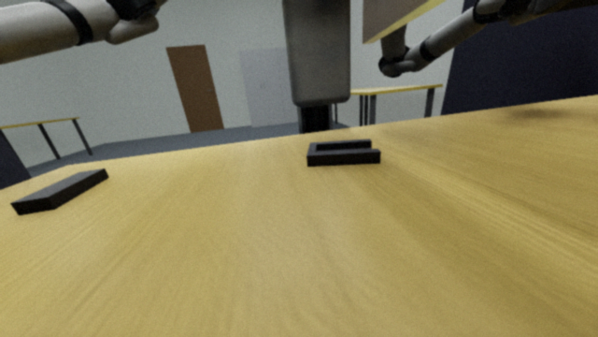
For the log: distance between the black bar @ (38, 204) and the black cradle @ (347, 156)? 0.294 metres.
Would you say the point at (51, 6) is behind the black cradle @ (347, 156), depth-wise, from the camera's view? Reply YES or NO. YES.
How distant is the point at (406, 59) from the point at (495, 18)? 0.228 metres.
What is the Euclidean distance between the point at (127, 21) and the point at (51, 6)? 0.104 metres.
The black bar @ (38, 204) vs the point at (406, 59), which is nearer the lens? The black bar @ (38, 204).
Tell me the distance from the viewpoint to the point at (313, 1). 0.490 metres.
